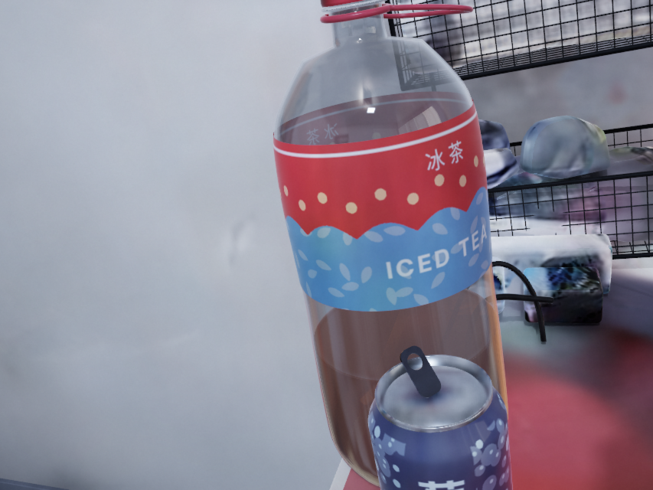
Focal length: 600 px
The z-distance from the camera to the large drink bottle at (386, 120) is 26.6 cm.
The z-distance from the camera to the spot at pixel (590, 132) is 53.5 cm.
The z-distance from the camera to the purple drink can at (458, 428) is 25.2 cm.
